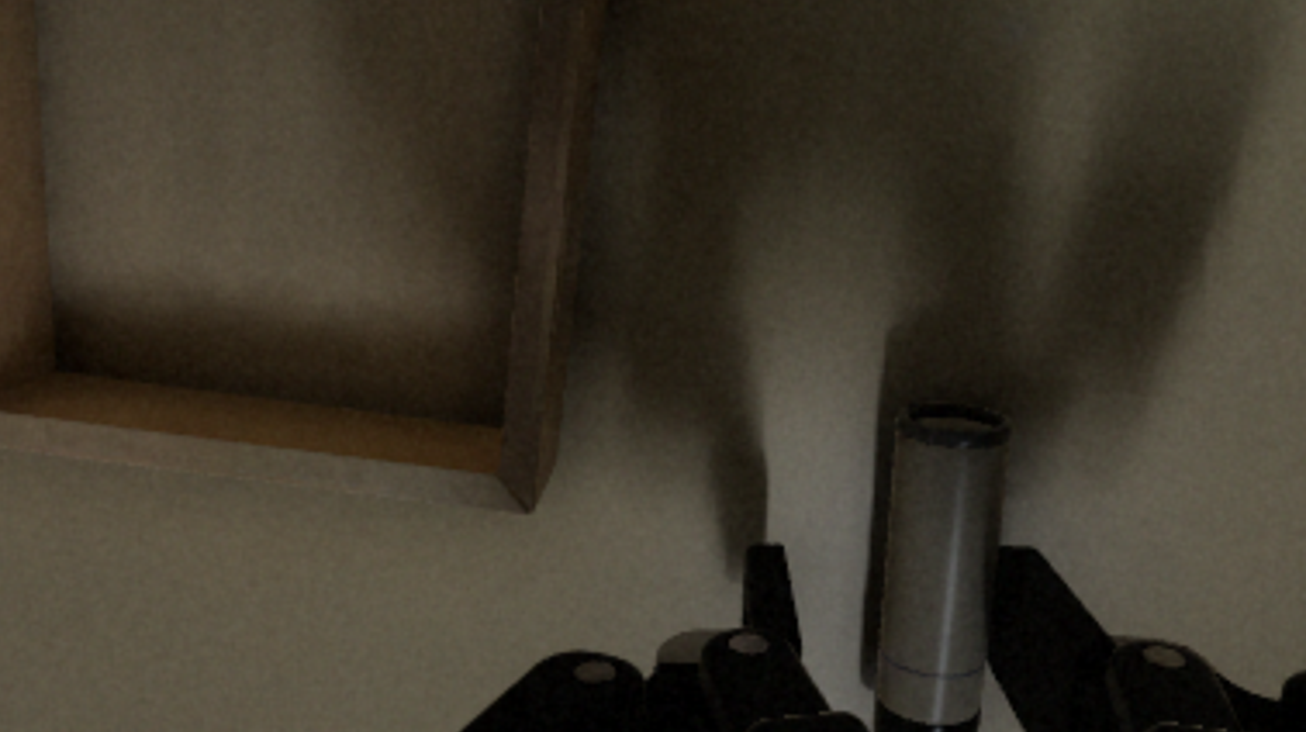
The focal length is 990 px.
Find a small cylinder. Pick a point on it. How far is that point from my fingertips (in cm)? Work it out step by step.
Where the fingertips would meet: pixel (885, 595), depth ≈ 16.9 cm
Small cylinder: pixel (927, 530), depth ≈ 15.7 cm
Ahead = object depth - fingertip depth = 15.7 - 16.9 = -1.2 cm
Right of the fingertips ≈ 0.5 cm
Down from the fingertips ≈ -1.2 cm
Distance = sqrt(ahead^2 + right^2 + down^2) = sqrt((-1.2)^2 + 0.5^2 + (-1.2)^2) = 1.8 cm
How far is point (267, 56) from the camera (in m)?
0.153
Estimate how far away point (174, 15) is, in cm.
15.1
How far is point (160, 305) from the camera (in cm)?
16.4
